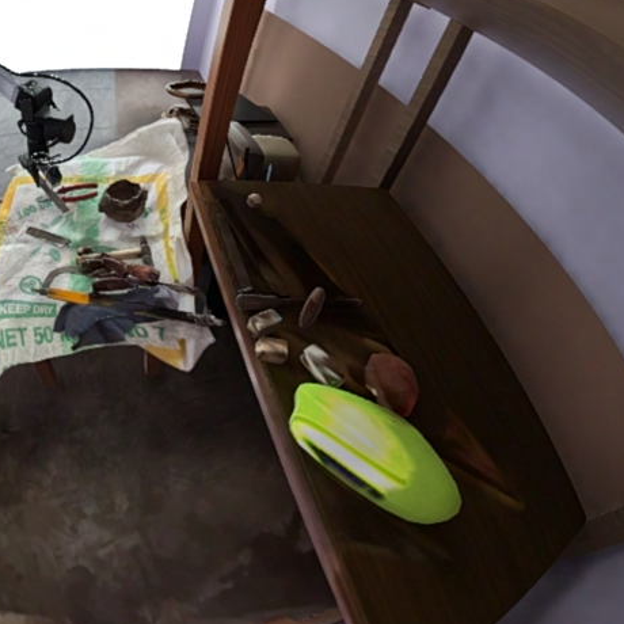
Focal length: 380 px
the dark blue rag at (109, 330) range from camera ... 69.3 centimeters
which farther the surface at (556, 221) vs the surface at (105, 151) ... the surface at (105, 151)
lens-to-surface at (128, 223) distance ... 90.5 centimeters
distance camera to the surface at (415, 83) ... 87.0 centimeters
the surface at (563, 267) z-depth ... 64.1 centimeters
